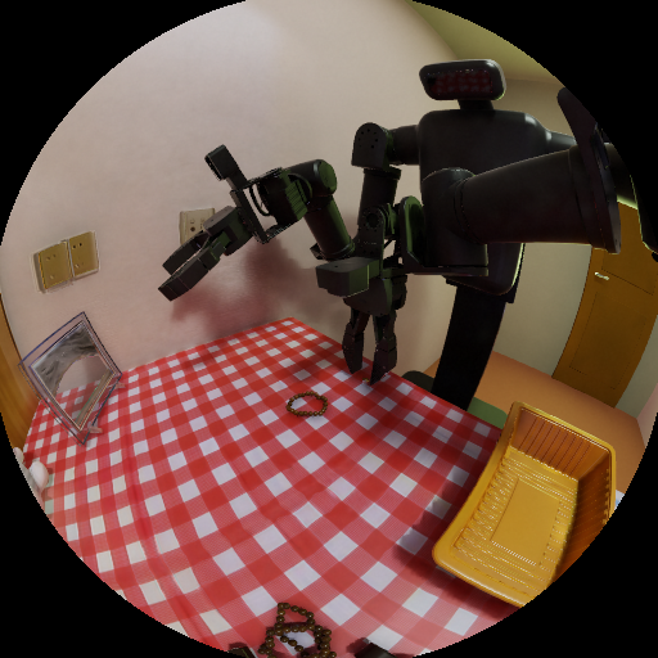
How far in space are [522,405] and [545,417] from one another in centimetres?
4.3

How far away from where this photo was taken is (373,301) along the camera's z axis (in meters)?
0.312

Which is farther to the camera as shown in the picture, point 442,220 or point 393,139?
point 393,139

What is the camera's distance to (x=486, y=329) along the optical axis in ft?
1.762

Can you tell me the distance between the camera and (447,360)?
65.4 cm

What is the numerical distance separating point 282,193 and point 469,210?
263mm

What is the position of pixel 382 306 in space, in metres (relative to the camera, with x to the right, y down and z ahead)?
(0.071, -0.030, 0.304)

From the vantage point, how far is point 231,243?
30.8 centimetres

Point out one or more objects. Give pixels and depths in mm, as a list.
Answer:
- orange plastic tray (544,456): 196 mm

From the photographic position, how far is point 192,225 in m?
0.410

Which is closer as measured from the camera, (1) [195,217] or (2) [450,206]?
(2) [450,206]

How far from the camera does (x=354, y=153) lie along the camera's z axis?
423 millimetres

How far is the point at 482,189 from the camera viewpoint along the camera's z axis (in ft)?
0.487

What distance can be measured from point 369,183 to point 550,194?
0.458m

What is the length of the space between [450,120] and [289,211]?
1.122 ft

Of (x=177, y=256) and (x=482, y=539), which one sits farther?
(x=177, y=256)

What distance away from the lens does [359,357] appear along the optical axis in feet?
1.347

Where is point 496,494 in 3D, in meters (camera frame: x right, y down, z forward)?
(0.205, 0.202, 0.182)
